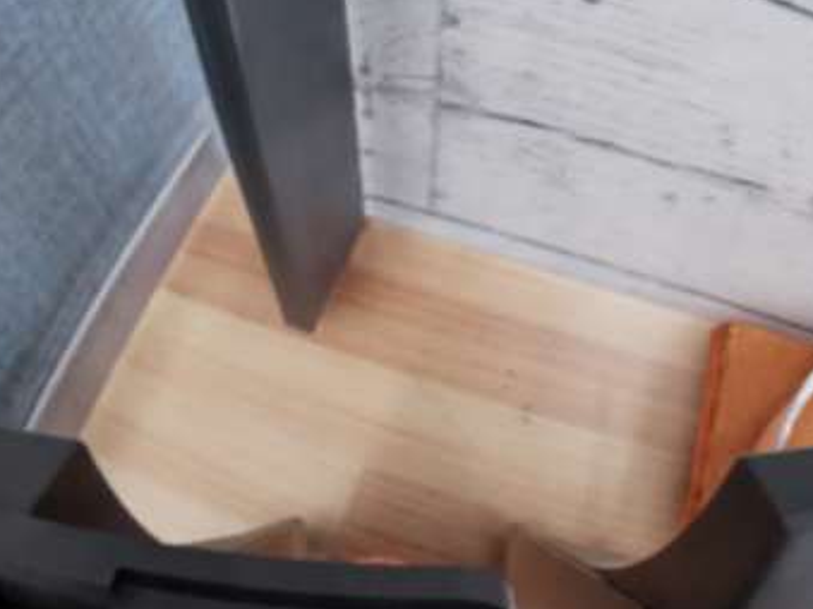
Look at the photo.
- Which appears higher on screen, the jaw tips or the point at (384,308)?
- the point at (384,308)
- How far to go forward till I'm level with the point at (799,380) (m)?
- 0.027 metres
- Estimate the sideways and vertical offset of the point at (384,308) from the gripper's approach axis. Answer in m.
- 0.009 metres to the left and 0.036 metres up
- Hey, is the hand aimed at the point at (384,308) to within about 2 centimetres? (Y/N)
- N
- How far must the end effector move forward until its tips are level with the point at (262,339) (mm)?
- 50 millimetres
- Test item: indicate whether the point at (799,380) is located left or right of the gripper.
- right
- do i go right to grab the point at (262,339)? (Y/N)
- N
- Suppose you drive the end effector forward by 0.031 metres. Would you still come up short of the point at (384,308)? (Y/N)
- Y
